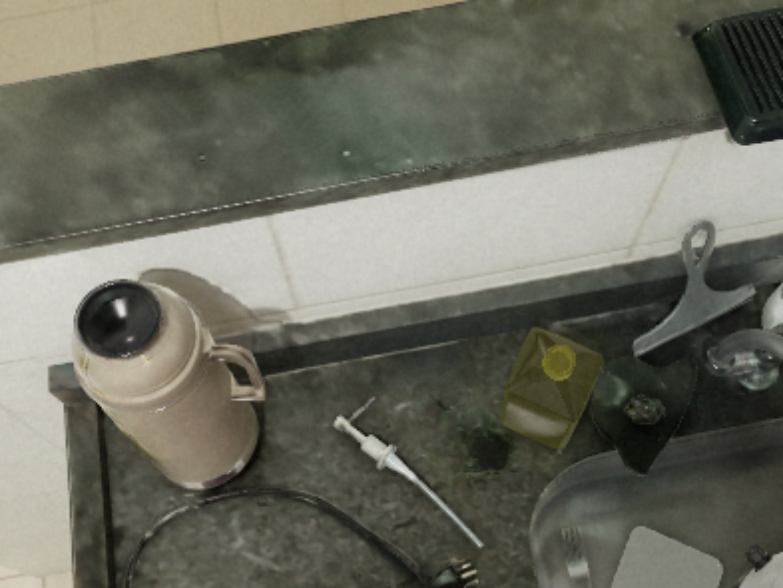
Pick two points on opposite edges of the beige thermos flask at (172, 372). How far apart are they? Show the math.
Real span ≈ 10.3 cm
Endpoints: (119, 426), (211, 334)
Span in pixels = √((211 - 119)² + (426 - 334)²) = 130 px
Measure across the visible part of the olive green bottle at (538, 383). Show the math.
Real span ≈ 7.1 cm
Endpoints: (512, 372), (587, 404)
Span in pixels = √((587 - 512)² + (404 - 372)²) = 82 px
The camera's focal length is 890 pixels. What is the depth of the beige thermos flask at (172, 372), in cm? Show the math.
Depth = focal length × real span / span in pixels = 890 × 10.3 / 130 = 70.5 cm
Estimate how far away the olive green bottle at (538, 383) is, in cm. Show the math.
Depth = focal length × real span / span in pixels = 890 × 7.1 / 82 = 77.1 cm
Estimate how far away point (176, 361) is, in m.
0.617
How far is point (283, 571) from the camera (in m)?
0.824
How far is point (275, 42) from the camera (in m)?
0.686
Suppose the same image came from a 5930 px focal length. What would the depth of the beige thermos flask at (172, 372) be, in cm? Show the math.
Depth = focal length × real span / span in pixels = 5930 × 10.3 / 130 = 469.8 cm
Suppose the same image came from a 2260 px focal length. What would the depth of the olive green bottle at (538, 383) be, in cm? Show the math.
Depth = focal length × real span / span in pixels = 2260 × 7.1 / 82 = 195.7 cm
